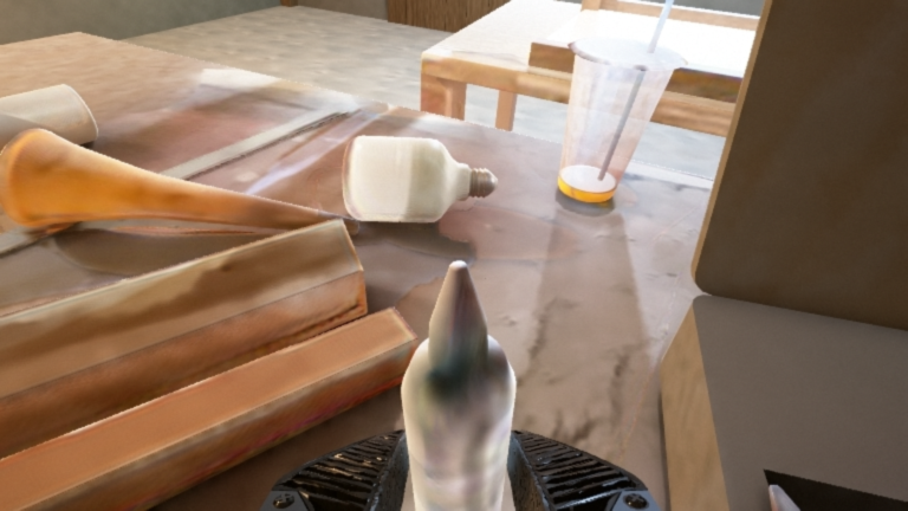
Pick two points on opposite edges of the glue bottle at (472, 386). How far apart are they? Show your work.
True size: about 3.1 cm
Edge pixels: (401, 386), (515, 386)
Size in pixels = 515 - 401 = 114 px
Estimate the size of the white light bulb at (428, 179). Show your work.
True size: about 13.3 cm
Edge pixels: (342, 179), (497, 179)
Size in pixels = 497 - 342 = 155 px
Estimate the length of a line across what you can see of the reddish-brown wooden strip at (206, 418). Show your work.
True size: about 4.8 cm
Edge pixels: (193, 384), (227, 469)
Size in pixels = sqrt((227 - 193)^2 + (469 - 384)^2) = 92 px
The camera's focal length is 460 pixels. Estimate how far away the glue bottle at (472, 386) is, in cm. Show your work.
Distance = focal length * true size / size in pixels = 460 * 3.1 / 114 = 12.5 cm
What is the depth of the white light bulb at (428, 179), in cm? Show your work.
Distance = focal length * true size / size in pixels = 460 * 13.3 / 155 = 39.5 cm
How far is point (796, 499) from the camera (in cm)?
19.0
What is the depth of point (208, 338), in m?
0.260
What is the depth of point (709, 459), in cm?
19.4
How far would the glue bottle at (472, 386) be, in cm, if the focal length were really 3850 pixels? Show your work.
Distance = focal length * true size / size in pixels = 3850 * 3.1 / 114 = 104.7 cm
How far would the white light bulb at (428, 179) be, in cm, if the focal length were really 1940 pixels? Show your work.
Distance = focal length * true size / size in pixels = 1940 * 13.3 / 155 = 166.5 cm
